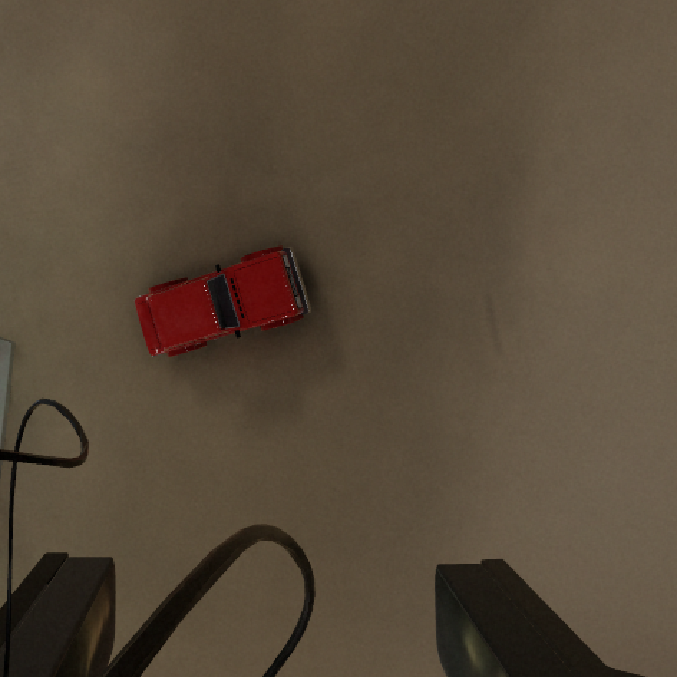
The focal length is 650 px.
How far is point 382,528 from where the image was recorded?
41.3 cm

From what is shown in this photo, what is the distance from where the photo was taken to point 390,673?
16.86 inches

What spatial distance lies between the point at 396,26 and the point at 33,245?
29.6 centimetres

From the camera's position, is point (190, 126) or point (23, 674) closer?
point (23, 674)

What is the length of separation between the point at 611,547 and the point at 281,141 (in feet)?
0.947

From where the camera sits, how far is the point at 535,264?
362 mm

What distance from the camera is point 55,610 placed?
0.115 meters

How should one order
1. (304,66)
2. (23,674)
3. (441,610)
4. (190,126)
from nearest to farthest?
(23,674) < (441,610) < (304,66) < (190,126)

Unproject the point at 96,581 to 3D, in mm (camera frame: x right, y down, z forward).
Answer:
(-47, 47, 127)

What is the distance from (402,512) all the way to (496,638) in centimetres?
29.5

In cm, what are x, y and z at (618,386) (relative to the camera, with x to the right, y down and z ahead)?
(14.3, 2.3, 36.3)

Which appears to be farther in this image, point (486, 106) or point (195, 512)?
point (195, 512)

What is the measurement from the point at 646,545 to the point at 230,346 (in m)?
0.253

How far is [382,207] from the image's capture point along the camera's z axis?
378 mm

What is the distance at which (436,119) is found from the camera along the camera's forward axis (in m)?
0.361

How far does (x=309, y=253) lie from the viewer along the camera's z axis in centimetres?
39.5

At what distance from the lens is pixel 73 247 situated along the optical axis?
17.42 inches
